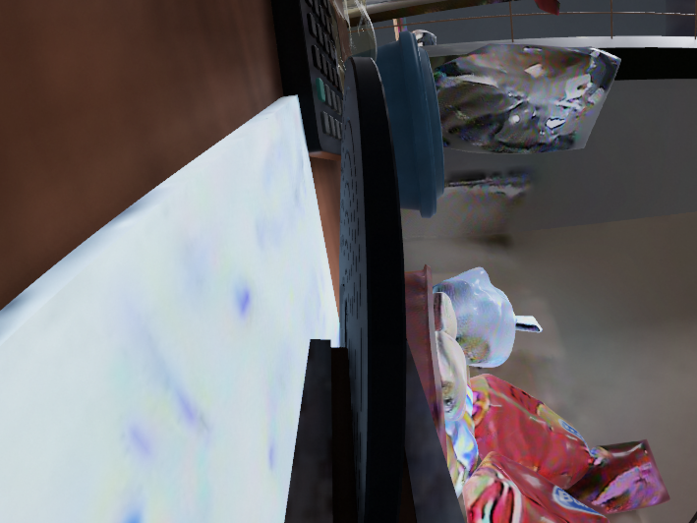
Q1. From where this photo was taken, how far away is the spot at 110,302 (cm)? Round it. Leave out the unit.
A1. 7

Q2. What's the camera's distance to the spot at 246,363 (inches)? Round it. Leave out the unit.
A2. 5

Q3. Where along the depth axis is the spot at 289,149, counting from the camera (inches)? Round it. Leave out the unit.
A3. 7

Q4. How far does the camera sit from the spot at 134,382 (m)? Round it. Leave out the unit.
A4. 0.07

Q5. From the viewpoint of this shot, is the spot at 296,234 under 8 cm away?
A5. Nope.

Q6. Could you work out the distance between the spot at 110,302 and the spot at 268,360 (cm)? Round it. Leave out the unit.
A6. 8

